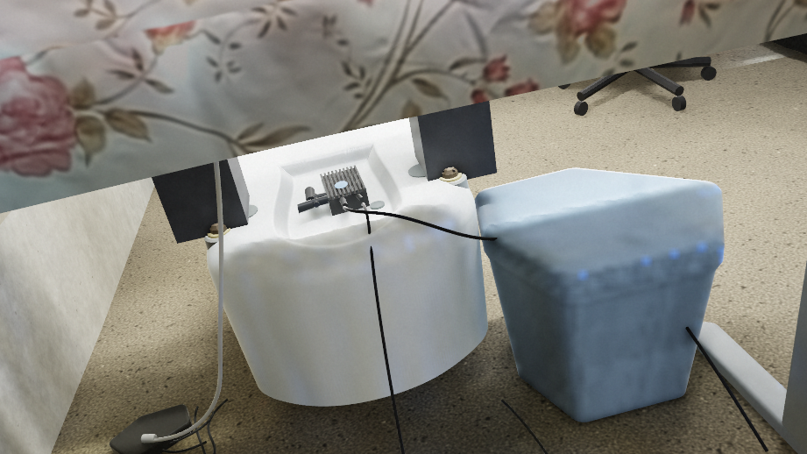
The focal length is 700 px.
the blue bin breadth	0.42 meters
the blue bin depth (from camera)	1.25 meters
